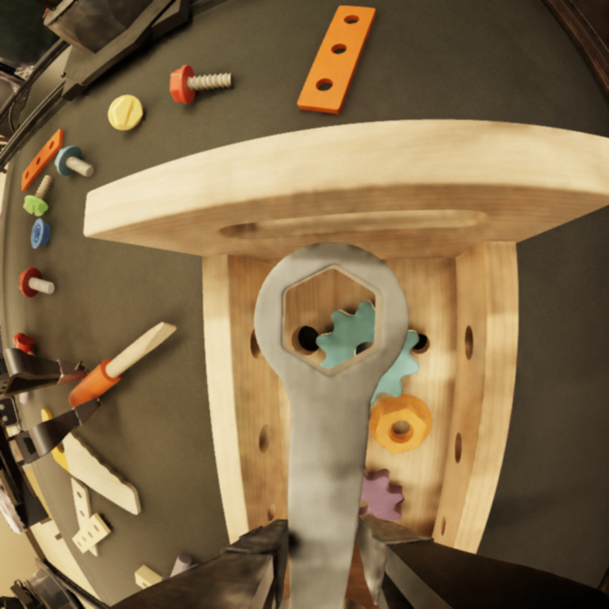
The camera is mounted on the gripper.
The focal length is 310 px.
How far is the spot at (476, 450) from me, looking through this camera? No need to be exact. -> 0.10 m.
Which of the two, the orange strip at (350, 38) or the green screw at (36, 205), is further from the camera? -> The green screw.
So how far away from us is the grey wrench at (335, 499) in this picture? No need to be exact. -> 0.07 m.
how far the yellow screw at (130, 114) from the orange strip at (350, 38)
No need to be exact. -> 0.19 m.
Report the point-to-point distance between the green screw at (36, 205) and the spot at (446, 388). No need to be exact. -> 0.41 m.
